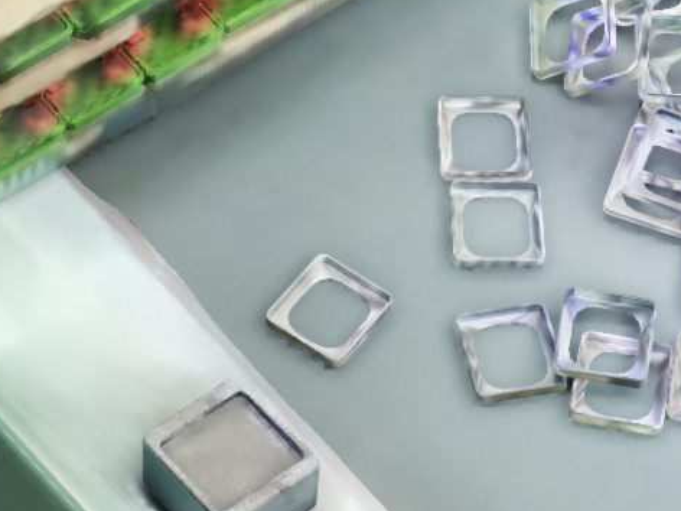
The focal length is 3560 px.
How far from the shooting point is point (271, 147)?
163.2cm

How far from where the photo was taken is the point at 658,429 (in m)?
1.548

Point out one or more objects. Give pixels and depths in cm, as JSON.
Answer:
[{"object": "grey square block", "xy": [254, 478], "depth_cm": 149.3}]

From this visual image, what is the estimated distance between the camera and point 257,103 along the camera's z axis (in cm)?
164.6

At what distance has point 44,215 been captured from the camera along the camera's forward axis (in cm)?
159.9

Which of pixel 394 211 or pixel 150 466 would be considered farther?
pixel 394 211

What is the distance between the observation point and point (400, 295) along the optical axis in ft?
5.210

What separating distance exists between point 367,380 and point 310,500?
0.244ft

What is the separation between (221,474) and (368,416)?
0.285 feet

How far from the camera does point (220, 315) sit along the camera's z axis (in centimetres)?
157.7

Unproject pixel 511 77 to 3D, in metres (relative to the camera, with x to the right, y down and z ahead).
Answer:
(0.079, -0.083, 1.662)

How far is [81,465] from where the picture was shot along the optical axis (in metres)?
1.525

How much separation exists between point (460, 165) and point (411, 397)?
12.9 centimetres

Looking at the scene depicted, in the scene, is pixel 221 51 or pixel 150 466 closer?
pixel 150 466

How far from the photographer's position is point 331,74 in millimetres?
1658

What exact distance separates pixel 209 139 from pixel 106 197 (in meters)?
0.058

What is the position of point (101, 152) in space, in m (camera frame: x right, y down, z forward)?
(-0.109, -0.047, 1.625)
